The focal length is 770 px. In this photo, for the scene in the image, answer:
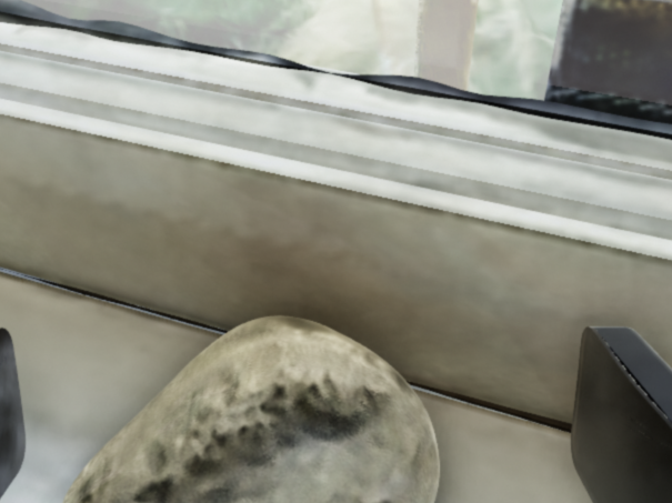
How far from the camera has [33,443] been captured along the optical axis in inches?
5.65

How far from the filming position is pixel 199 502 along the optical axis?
107 millimetres

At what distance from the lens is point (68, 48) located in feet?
0.488

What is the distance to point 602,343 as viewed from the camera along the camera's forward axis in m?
0.099

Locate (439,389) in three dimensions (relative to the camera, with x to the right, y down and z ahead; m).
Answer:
(0.021, 0.027, 0.153)

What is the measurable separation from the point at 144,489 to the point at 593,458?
0.203ft

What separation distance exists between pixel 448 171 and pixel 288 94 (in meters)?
0.032

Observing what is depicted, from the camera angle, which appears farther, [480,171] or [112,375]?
[112,375]

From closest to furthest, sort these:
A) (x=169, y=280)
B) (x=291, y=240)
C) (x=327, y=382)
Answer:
(x=327, y=382), (x=291, y=240), (x=169, y=280)

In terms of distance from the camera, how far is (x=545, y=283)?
12.5cm

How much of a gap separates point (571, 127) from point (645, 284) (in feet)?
0.093

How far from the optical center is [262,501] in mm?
108

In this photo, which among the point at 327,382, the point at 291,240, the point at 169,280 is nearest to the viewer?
the point at 327,382

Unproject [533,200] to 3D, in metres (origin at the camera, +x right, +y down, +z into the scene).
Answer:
(0.031, -0.008, 0.121)

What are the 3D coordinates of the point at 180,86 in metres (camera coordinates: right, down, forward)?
(-0.029, -0.031, 0.142)

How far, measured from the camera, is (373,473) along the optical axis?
111 millimetres

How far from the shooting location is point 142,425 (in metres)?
0.121

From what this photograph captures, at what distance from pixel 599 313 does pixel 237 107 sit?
71mm

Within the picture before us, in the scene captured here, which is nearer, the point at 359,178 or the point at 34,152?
the point at 359,178

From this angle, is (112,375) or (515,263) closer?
(515,263)

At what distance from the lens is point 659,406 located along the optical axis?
0.083 meters

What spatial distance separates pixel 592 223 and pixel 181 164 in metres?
0.070
